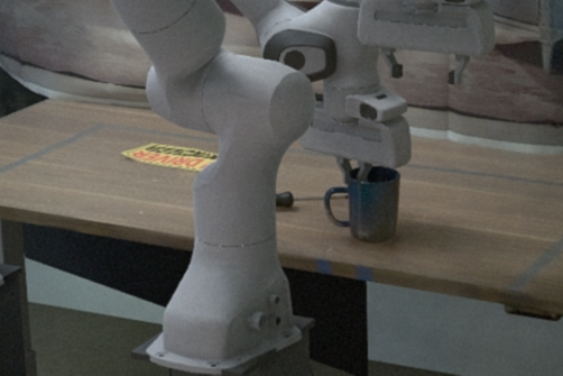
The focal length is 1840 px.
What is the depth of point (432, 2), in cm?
255.4
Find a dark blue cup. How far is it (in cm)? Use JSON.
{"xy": [368, 226], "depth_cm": 282.9}
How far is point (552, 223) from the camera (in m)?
2.911
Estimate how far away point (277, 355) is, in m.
2.487
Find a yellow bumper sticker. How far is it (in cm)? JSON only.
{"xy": [167, 156], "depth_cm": 330.4}
